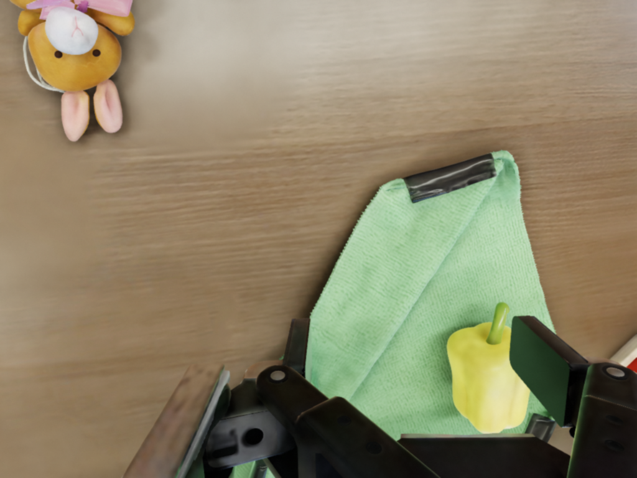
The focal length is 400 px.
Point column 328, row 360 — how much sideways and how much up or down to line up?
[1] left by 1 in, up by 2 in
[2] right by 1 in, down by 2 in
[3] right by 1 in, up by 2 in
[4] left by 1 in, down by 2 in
4
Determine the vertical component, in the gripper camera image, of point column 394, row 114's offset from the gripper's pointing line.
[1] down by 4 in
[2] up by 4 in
2
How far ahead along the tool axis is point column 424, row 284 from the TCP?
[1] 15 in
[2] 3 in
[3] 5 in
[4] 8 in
2
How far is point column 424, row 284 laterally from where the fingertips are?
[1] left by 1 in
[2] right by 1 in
2
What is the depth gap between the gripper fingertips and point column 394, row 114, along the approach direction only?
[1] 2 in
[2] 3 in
2
